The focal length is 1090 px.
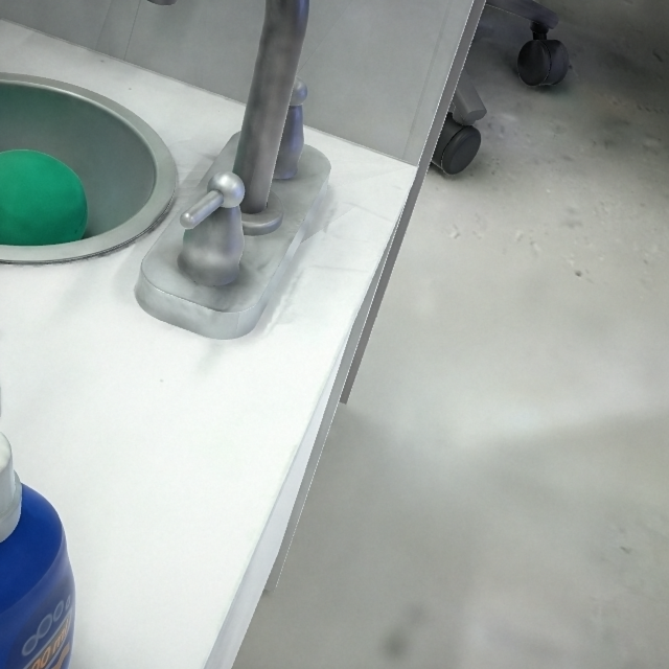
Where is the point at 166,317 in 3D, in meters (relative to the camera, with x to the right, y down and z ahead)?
(-0.075, -0.008, 0.488)

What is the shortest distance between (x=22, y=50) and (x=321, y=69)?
17.5 centimetres

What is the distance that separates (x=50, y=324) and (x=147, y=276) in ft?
0.16

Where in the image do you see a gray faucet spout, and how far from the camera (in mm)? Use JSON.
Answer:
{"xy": [268, 117], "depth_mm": 494}

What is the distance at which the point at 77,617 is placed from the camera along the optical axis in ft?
1.22

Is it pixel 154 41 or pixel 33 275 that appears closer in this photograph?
pixel 33 275

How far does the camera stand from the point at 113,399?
0.45 metres

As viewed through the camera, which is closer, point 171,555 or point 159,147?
point 171,555

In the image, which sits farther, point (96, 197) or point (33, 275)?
point (96, 197)

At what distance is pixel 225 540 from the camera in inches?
16.10

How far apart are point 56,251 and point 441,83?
237mm

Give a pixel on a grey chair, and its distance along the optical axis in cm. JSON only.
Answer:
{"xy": [535, 62], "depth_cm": 175.1}

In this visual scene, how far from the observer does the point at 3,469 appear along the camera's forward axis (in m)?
0.25

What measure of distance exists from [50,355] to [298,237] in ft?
0.48

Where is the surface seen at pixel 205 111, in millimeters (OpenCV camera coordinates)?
(-75, -129, 630)

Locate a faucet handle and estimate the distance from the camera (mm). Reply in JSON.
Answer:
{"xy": [213, 258], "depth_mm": 482}

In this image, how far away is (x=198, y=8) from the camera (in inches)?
24.27

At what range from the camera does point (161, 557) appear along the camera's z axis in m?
0.40

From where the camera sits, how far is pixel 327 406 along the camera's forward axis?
0.78 metres

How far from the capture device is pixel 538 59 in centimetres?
174.3
